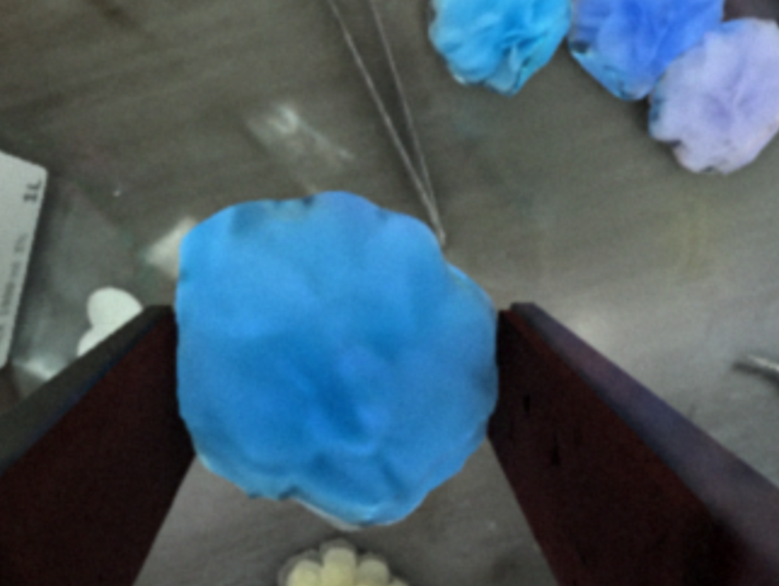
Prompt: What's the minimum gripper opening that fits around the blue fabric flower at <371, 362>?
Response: Just about 4.4 cm.

